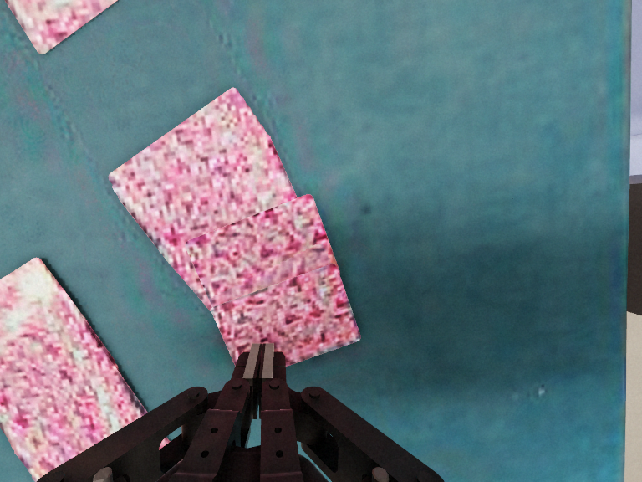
How far away does the pink speckled card at x=301, y=328 sit from the point where this was shot in cm? Leave out the unit. Answer: 17.5
What's the 3D distance the pink strip at x=175, y=172 to pixel x=171, y=207 in cm? Leave out the unit. Answer: 2.2
How far back from the lens is pixel x=85, y=457 in cm? Leave out the unit. Answer: 7.8
does pixel x=28, y=405 exceed 7cm in distance from the camera Answer: Yes.
Tell me how far into the scene the pink strip at x=175, y=172 sits, measured from the camera. Give it in cm. Leave out the unit. Answer: 15.2
